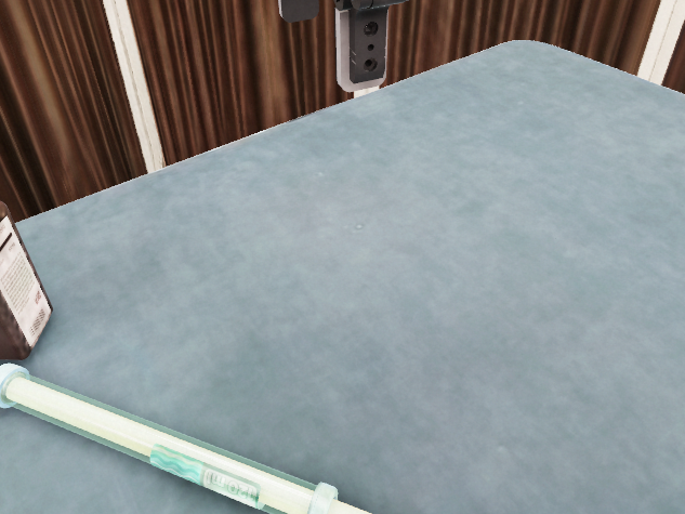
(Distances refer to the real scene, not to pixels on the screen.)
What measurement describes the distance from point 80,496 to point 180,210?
1.008 ft

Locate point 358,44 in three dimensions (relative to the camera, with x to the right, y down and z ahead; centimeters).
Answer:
(0.7, -8.9, 23.3)

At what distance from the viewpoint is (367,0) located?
0.665ft

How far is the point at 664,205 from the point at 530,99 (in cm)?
24.5

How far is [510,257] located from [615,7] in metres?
0.706

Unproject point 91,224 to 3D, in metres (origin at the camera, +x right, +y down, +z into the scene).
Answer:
(-0.272, -0.035, 0.601)

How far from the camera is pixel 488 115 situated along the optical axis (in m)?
0.754

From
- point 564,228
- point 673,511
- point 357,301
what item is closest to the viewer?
point 673,511

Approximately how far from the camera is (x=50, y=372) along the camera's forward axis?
0.465 metres

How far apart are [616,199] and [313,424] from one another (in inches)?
15.95

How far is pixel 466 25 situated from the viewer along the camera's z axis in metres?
1.085

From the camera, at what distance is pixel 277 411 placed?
44.2cm

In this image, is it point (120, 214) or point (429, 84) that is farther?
point (429, 84)

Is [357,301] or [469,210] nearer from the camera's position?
[357,301]

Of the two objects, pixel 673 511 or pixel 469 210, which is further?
pixel 469 210

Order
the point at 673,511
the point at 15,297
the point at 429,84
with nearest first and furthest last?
the point at 673,511 → the point at 15,297 → the point at 429,84

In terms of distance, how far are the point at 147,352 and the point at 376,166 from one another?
0.337 meters

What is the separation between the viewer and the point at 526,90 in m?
0.802

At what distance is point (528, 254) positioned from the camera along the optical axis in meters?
0.563

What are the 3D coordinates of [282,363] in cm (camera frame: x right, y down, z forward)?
(-4.9, 8.4, 47.3)

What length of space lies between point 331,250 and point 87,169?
745 millimetres

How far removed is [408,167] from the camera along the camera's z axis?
2.201 feet

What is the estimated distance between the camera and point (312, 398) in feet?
1.477
